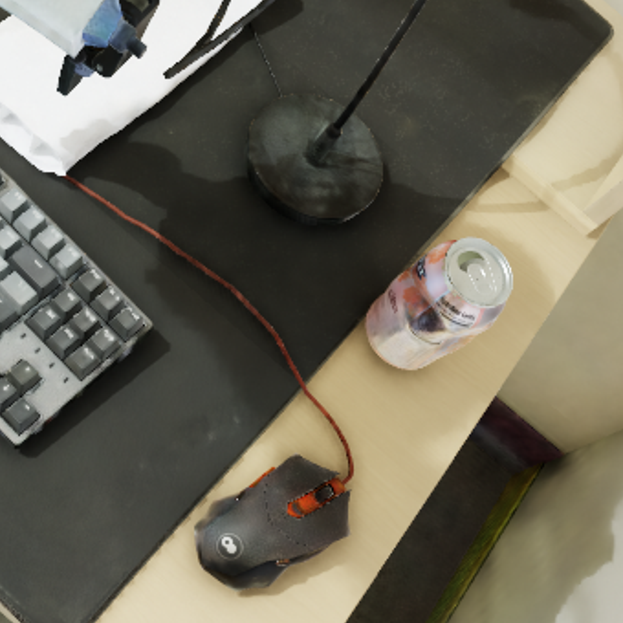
| the pink soda can at (427, 327) end-to-end length | 12.4 centimetres |
| gripper opening for the black computer mouse at (284, 535) | 6.2 centimetres |
| larger camera distance the black desk lamp at (338, 165) or the black computer mouse at (284, 535) | The black desk lamp |
| the pink soda can at (427, 327) range from camera | 71.2 centimetres |
